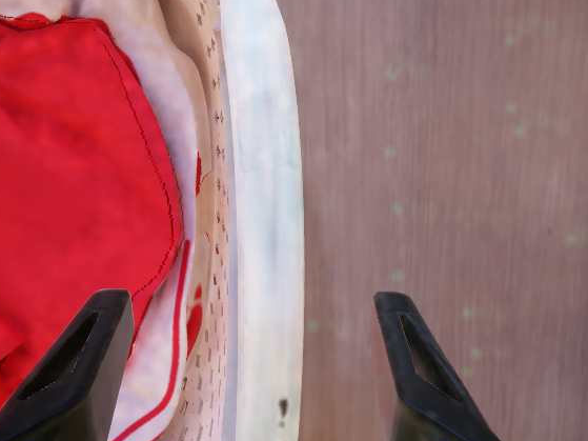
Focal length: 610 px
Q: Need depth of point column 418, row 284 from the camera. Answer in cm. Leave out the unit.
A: 26.0
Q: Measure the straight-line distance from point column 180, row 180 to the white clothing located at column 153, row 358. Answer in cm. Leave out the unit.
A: 5.9
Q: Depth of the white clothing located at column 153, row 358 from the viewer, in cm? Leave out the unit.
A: 20.0
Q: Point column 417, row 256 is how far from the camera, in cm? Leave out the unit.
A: 25.7
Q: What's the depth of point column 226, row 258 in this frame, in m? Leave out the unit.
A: 0.197
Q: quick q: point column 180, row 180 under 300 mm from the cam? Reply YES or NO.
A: YES.
